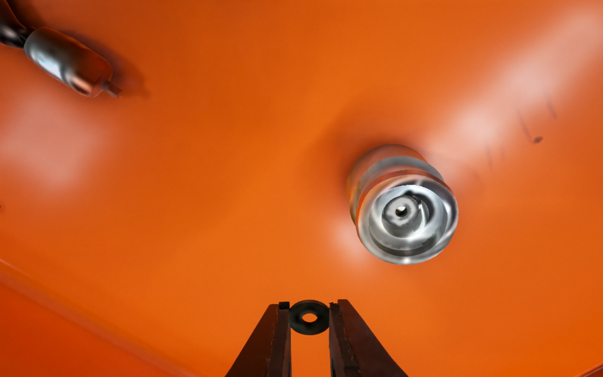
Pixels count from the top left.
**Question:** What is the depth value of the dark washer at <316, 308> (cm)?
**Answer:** 9.2 cm

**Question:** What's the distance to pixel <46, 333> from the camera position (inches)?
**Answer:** 6.2 in

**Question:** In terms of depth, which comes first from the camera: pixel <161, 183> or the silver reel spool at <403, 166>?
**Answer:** the silver reel spool at <403, 166>

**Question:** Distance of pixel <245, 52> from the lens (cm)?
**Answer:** 11.9 cm

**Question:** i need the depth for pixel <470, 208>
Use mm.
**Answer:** 144 mm

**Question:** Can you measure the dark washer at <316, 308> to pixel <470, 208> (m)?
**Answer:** 0.083 m

